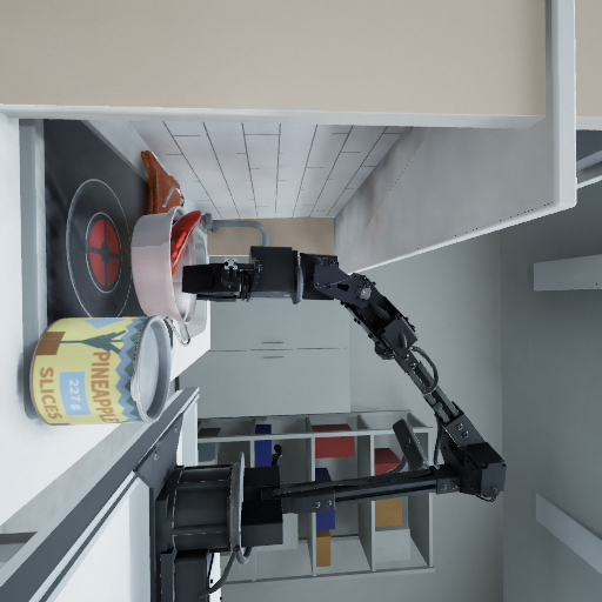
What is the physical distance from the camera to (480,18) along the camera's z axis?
0.607ft

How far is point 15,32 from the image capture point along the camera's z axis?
173 mm

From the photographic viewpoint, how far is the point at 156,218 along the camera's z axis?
0.28 m

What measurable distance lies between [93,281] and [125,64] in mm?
144

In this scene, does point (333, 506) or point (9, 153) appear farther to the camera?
point (333, 506)

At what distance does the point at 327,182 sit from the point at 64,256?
1.366ft

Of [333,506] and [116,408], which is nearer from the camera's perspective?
[116,408]

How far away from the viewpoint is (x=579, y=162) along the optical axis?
322 mm

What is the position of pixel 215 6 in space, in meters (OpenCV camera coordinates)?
(-0.042, -0.144, 0.178)

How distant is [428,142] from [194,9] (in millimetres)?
222

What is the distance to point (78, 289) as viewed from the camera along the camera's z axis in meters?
0.24

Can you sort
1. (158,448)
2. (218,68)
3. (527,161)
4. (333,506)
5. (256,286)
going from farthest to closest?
(333,506) > (158,448) > (256,286) > (527,161) > (218,68)

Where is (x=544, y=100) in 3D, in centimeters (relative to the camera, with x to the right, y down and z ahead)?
(12.6, -10.3, 18.7)

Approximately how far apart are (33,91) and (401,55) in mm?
180

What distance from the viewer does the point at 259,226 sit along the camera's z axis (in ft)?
2.31

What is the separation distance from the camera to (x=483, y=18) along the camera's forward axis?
185 millimetres

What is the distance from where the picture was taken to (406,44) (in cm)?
18.3
